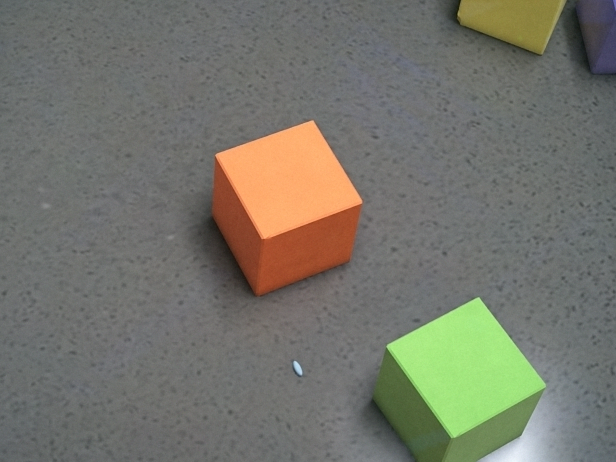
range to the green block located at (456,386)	66 cm
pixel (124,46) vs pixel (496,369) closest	pixel (496,369)
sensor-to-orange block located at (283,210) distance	71 cm
